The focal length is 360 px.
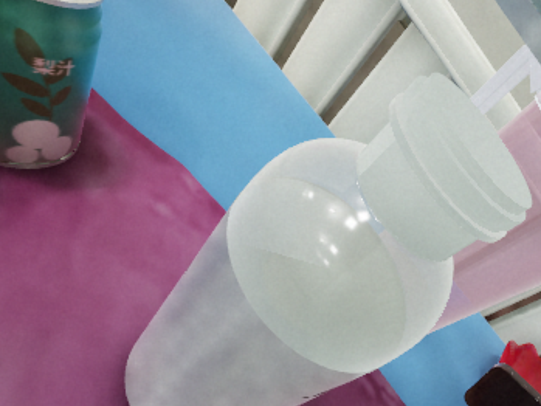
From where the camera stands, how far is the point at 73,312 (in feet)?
0.592

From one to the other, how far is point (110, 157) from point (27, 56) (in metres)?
0.079

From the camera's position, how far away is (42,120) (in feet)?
0.667

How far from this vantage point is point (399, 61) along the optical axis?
1.314ft

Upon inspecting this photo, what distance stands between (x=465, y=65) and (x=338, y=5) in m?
0.147

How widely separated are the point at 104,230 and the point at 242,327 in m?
0.150

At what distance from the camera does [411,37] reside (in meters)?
0.388

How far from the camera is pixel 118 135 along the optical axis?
0.877ft

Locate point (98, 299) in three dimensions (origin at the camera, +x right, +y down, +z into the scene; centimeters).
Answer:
(-7.8, 5.3, 18.9)

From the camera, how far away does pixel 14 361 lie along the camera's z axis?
0.158 meters

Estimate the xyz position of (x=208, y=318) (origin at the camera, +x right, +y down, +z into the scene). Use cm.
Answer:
(-1.5, 3.4, 9.8)

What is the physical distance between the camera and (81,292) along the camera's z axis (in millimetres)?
189

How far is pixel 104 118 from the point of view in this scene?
27.1 centimetres

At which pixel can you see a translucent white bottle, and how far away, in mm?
(306, 223), 77 mm
